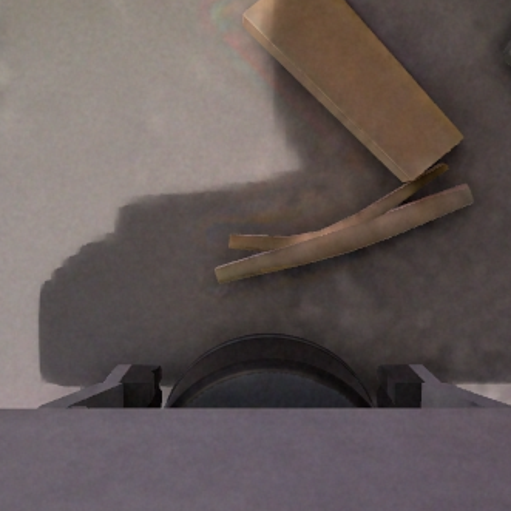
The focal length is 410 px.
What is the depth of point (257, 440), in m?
0.080
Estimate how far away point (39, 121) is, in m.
0.151
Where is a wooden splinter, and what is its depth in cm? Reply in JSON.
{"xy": [283, 255], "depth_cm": 14.7}
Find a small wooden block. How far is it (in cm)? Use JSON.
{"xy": [315, 36], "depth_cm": 13.9}
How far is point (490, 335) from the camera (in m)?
0.157
